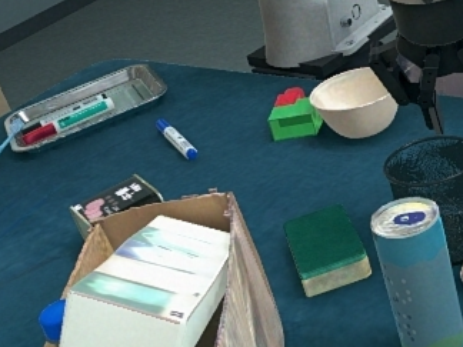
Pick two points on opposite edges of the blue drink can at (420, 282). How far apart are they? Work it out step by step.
Actual size ≈ 5.3 cm
Endpoints: (387, 290), (452, 276)
Size in the image = √((452 − 387)² + (290 − 276)²) = 66 px
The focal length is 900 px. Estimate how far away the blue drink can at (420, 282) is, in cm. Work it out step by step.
Depth = focal length × actual size ÷ size in the image = 900 × 5.3 ÷ 66 = 72.3 cm
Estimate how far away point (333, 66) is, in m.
1.33
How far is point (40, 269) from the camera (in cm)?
106.2
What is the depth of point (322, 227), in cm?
92.2
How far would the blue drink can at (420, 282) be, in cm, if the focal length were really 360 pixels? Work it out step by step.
Depth = focal length × actual size ÷ size in the image = 360 × 5.3 ÷ 66 = 28.9 cm
